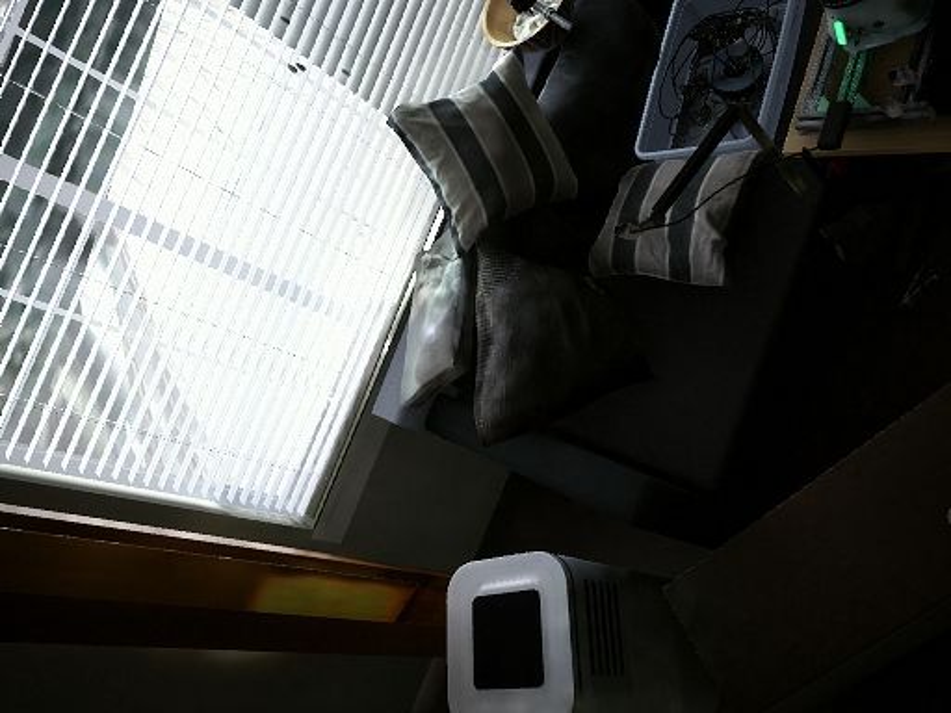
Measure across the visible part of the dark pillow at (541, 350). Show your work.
Real span ≈ 51.4 cm
Edges: (496, 246), (570, 414)
Span in the image = √((570 - 496)² + (414 - 246)²) = 184 px
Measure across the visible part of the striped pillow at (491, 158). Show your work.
Real span ≈ 37.2 cm
Edges: (456, 91), (520, 211)
Span in the image = √((520 - 456)² + (211 - 91)²) = 136 px
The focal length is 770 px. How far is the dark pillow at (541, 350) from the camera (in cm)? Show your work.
Depth = focal length · real span / span in the image = 770 · 51.4 / 184 = 215.1 cm
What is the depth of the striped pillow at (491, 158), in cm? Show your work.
Depth = focal length · real span / span in the image = 770 · 37.2 / 136 = 210.6 cm
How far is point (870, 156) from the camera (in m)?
2.256
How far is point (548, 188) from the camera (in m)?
2.186
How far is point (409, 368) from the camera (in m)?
2.270
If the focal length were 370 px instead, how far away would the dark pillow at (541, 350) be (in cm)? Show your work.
Depth = focal length · real span / span in the image = 370 · 51.4 / 184 = 103.4 cm
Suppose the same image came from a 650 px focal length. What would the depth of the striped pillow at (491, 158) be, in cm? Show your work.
Depth = focal length · real span / span in the image = 650 · 37.2 / 136 = 177.8 cm
